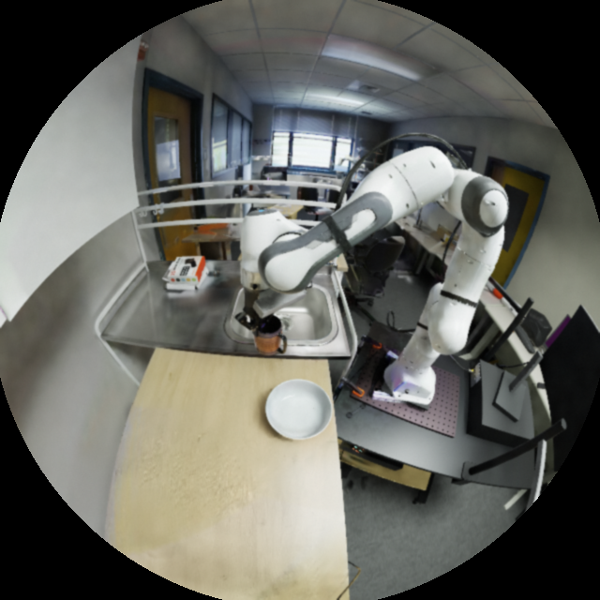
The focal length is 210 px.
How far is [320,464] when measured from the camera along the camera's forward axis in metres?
0.442

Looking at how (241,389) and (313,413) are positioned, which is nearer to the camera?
(313,413)

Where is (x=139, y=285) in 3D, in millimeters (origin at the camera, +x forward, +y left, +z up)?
(960, 902, 81)

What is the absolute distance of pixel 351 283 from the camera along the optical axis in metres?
1.917

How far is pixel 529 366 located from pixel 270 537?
3.434 feet

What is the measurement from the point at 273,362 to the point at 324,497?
17.96 inches

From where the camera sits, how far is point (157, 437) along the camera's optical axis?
42.9 cm

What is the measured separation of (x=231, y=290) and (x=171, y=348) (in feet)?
1.323

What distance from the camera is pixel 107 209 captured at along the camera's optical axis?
0.415m

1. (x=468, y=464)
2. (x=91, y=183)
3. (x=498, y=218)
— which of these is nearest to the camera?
(x=498, y=218)

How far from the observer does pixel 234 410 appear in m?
0.546

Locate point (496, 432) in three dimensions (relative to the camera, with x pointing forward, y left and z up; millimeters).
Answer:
(448, -748, -505)

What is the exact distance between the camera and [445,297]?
0.429m

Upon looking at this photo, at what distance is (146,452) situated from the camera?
15.05 inches

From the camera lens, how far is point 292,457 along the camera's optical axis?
1.487 feet

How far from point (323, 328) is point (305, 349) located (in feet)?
0.826

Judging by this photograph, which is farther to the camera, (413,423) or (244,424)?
(413,423)
